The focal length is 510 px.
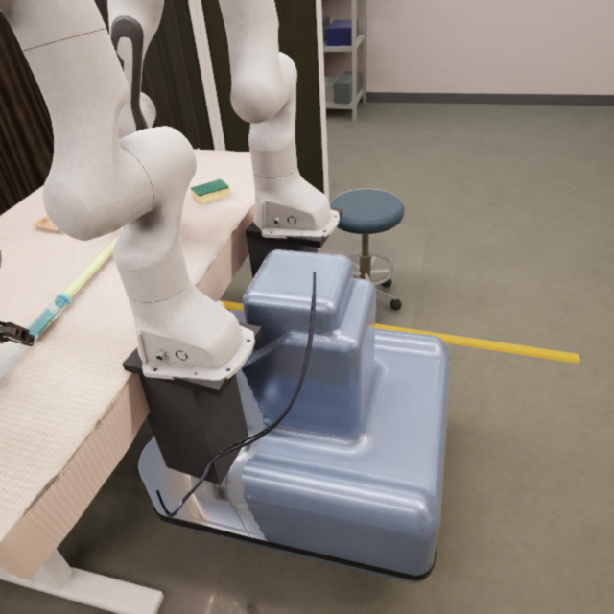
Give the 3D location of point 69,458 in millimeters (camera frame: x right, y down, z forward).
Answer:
(-374, 238, 801)

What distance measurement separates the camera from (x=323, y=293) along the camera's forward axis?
1040 millimetres

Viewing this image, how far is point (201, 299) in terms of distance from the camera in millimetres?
908

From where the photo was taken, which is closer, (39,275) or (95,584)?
(39,275)

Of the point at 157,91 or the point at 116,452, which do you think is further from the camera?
the point at 157,91

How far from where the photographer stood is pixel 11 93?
1.832 meters

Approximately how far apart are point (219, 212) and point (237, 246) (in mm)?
119

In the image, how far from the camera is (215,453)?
1066 mm

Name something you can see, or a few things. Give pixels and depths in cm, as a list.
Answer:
- stool (370,208): 191.8 cm

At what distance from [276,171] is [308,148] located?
4.778ft

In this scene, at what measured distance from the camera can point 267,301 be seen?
104.6 cm

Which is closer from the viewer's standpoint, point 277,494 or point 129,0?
point 129,0

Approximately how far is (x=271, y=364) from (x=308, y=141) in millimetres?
1717

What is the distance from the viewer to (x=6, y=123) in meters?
1.889

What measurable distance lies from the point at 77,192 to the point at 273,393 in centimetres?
66.1

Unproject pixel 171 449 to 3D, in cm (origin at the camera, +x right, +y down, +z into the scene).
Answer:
(-29.4, 30.8, 110.2)

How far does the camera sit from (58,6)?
0.611 metres

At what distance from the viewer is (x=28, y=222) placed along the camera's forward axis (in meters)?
1.440
